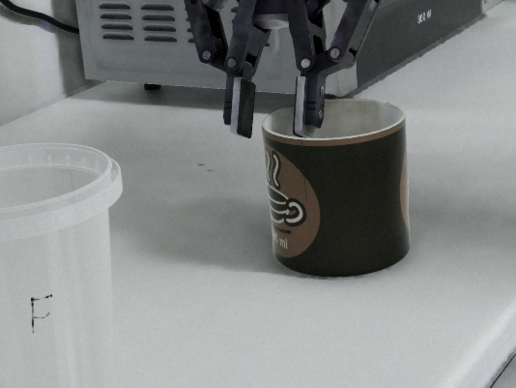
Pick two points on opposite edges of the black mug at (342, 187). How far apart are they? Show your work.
True size ~ 8.7 cm
Opposite edges: (267, 191), (408, 184)
Apparent size = sqrt((408 - 267)**2 + (191 - 184)**2) = 141 px
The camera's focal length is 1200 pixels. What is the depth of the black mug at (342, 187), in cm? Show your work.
Distance from the camera = focal length * true size / apparent size = 1200 * 8.7 / 141 = 74.0 cm
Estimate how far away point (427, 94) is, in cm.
111.6
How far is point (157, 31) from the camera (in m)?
1.141
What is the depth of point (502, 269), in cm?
72.7
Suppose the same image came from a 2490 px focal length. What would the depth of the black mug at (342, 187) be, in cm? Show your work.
Distance from the camera = focal length * true size / apparent size = 2490 * 8.7 / 141 = 153.6 cm
